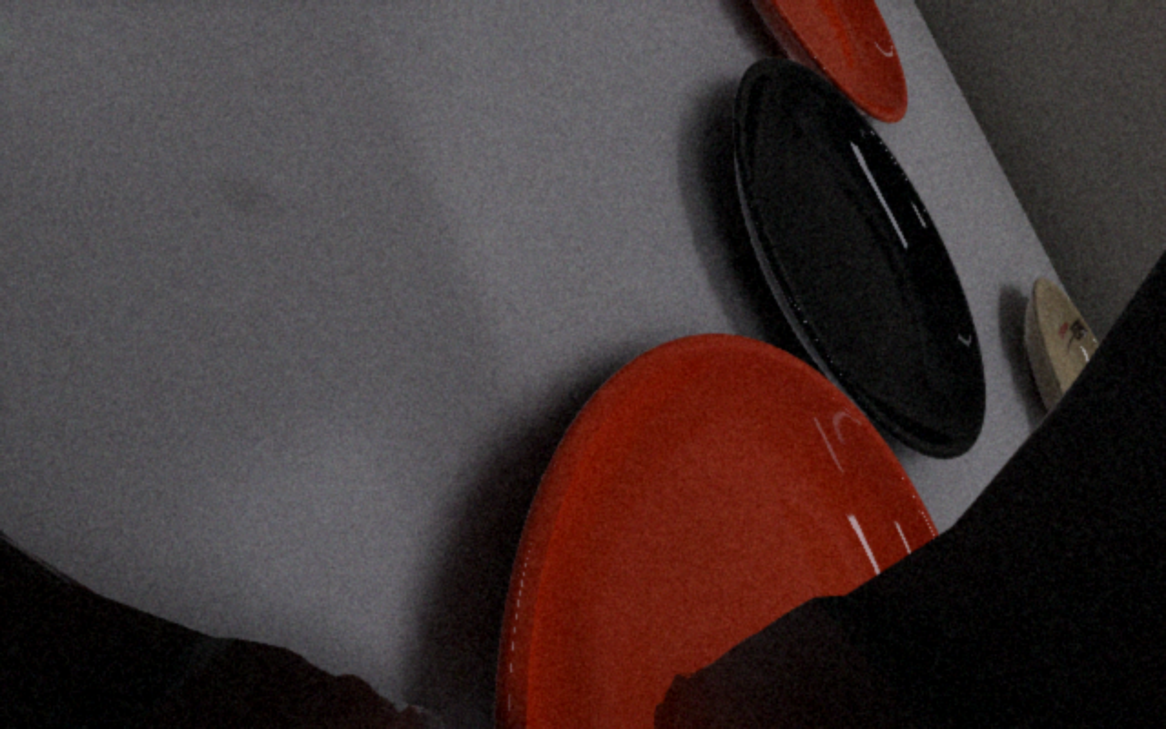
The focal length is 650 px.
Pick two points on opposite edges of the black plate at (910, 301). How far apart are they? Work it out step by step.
Actual size ≈ 14.4 cm
Edges: (755, 62), (954, 459)
Size in pixels = √((954 − 755)² + (459 − 62)²) = 444 px
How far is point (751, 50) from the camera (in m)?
0.26
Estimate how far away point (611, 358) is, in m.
0.14
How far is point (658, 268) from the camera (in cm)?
16.8
